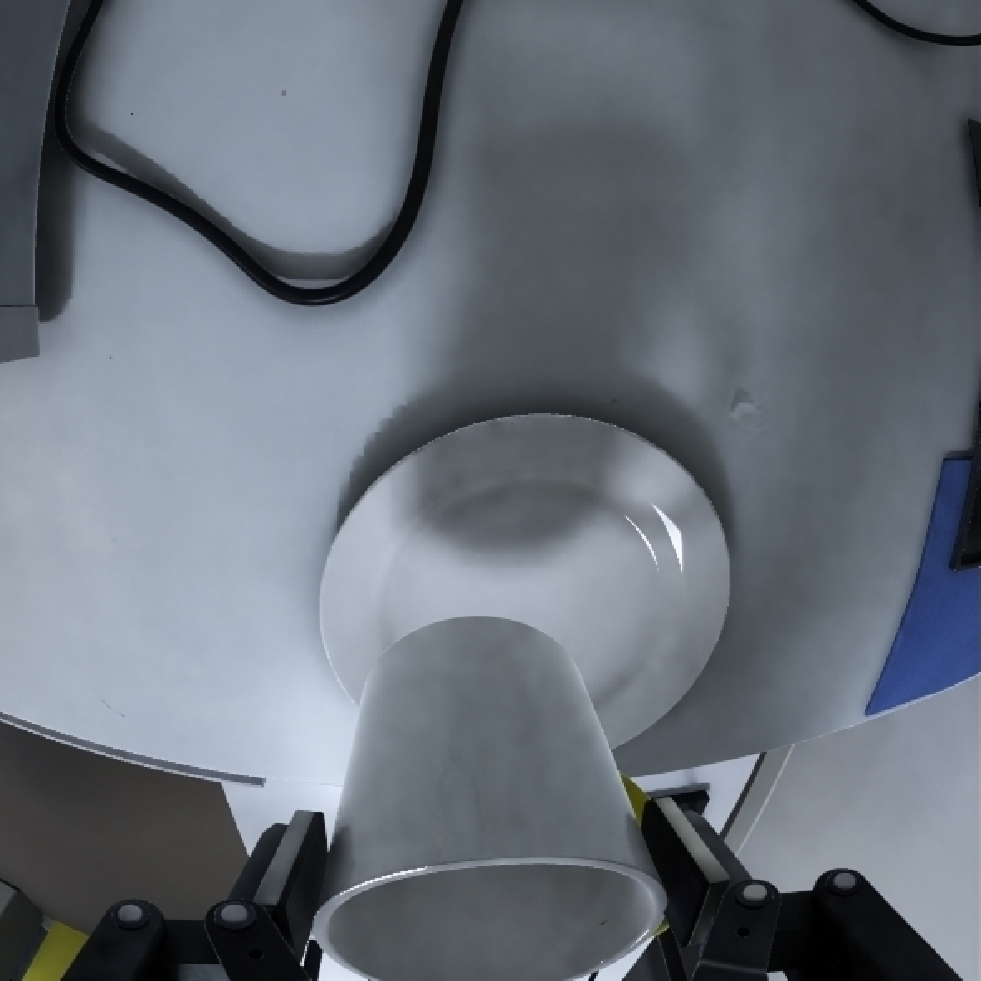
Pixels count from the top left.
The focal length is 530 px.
<question>How far forward is the black power cable @ column 214, row 234, measured from the fingertips along where the gripper points, in mm? Format: JSON</question>
<answer>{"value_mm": 70}</answer>
<question>Work out how much the end effector should move sideways and vertically to point at the black power cable @ column 214, row 234. In mm, please. Format: JSON Use signs: + is left and down.</question>
<answer>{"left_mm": 108, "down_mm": -191}</answer>
<question>Depth of the blue cloth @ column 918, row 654 from the viewer, in mm? Format: JSON</question>
<answer>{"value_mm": 248}</answer>
